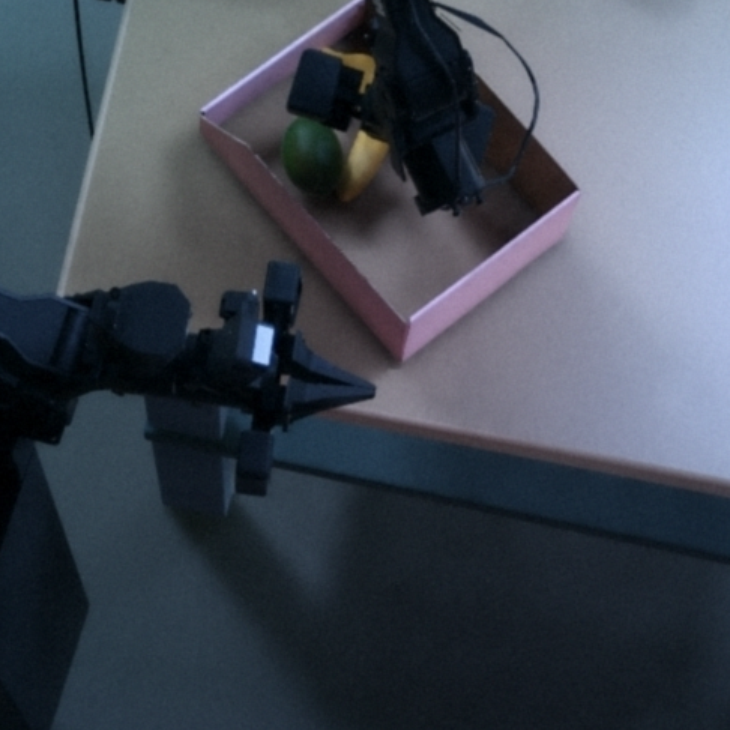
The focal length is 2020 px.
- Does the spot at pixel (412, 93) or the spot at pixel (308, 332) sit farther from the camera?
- The spot at pixel (308, 332).
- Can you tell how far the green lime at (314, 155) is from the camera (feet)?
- 6.2 feet.
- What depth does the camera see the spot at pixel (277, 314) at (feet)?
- 5.4 feet.
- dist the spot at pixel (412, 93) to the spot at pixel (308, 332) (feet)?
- 1.1 feet.
